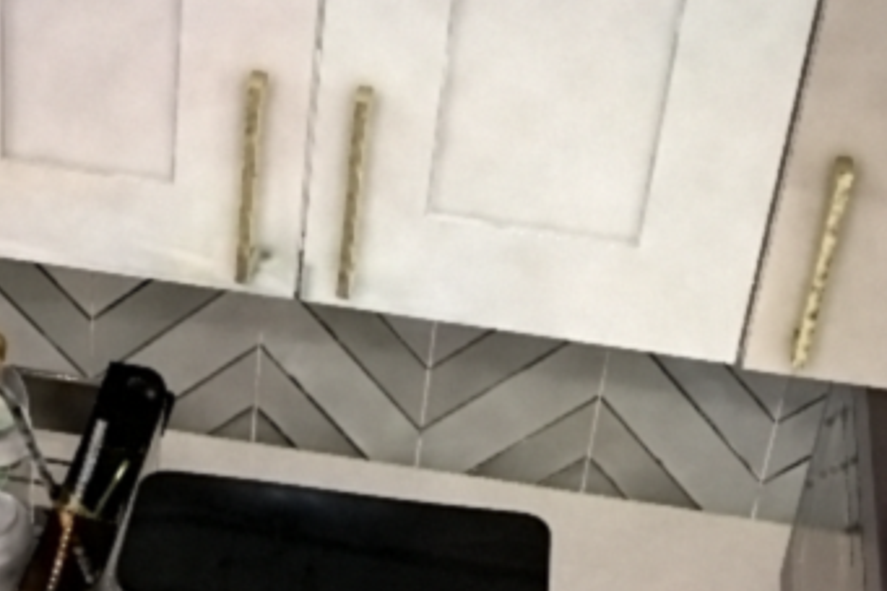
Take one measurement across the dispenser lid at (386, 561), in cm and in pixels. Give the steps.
True size ≈ 28.5 cm
Edge pixels: (125, 529), (548, 581)
Size in pixels = sqrt((548 - 125)^2 + (581 - 529)^2) = 426 px
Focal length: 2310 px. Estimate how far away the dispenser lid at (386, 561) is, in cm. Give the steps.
Distance = focal length * true size / size in pixels = 2310 * 28.5 / 426 = 154.5 cm
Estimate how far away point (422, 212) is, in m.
1.525
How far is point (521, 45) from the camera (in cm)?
144.7
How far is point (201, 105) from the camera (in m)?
1.500
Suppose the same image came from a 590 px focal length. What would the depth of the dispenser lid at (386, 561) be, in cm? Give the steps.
Distance = focal length * true size / size in pixels = 590 * 28.5 / 426 = 39.5 cm
